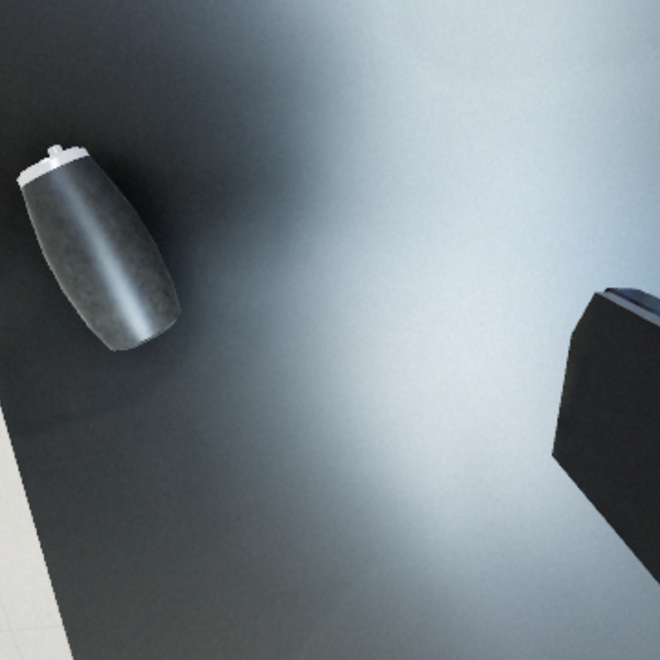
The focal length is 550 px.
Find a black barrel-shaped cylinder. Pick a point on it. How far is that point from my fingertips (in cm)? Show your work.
Where the fingertips would meet: pixel (266, 363), depth ≈ 7.4 cm
Black barrel-shaped cylinder: pixel (121, 279), depth ≈ 13.4 cm
Forward = object depth - fingertip depth = 13.4 - 7.4 = 6.0 cm
Right of the fingertips ≈ -3.4 cm
Down from the fingertips ≈ -1.7 cm
Total distance = √(forward² + right² + down²) = √(6.0² + (-3.4)² + (-1.7)²) = 7.1 cm
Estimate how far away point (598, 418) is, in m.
0.067
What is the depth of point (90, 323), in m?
0.141
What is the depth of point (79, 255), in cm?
13.1
